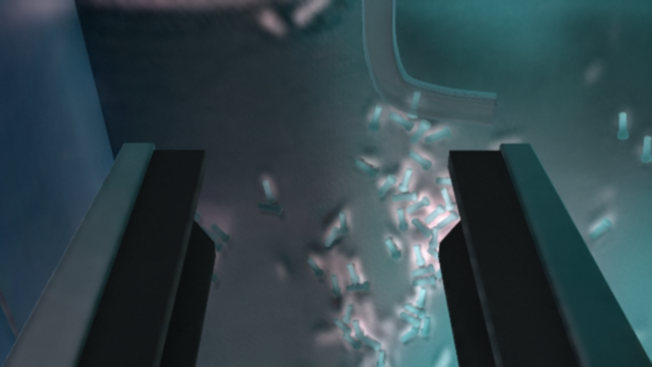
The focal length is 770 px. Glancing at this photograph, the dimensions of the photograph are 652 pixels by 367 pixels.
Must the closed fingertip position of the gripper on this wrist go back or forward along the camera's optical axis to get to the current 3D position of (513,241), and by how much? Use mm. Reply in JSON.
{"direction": "back", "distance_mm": 24}

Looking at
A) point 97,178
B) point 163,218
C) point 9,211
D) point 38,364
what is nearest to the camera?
point 38,364

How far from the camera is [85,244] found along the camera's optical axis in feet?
0.303

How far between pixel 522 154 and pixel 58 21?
0.138 meters

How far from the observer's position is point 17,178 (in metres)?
0.161

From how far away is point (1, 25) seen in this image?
0.159 m

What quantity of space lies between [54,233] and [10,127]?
0.107ft

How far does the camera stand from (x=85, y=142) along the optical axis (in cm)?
21.5

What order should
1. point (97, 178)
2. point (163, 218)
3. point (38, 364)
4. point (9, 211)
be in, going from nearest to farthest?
1. point (38, 364)
2. point (163, 218)
3. point (9, 211)
4. point (97, 178)

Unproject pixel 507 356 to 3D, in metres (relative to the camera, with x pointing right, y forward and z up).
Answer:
(0.019, 0.078, -0.018)

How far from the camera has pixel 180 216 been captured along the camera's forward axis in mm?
99

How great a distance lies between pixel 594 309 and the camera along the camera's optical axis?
0.272ft

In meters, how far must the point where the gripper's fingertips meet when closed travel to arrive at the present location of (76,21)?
0.131

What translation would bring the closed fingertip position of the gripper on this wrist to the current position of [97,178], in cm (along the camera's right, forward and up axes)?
(-6.7, 10.8, 0.4)

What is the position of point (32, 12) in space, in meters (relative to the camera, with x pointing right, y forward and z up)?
(-0.069, 0.179, 0.040)

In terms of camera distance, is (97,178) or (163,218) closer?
(163,218)

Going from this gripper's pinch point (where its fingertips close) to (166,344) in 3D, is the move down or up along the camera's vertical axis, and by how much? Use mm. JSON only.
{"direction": "down", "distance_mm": 17}

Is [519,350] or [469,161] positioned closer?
[519,350]

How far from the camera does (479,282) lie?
9.0 cm

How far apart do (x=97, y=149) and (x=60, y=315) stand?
153 mm

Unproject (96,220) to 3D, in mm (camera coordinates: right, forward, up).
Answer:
(-29, 96, -5)

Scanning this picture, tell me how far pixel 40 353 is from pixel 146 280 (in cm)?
1.5

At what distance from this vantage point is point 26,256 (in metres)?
0.162

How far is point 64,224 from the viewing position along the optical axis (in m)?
0.190

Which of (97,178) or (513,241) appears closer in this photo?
(513,241)

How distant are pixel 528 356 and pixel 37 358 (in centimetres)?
5.0
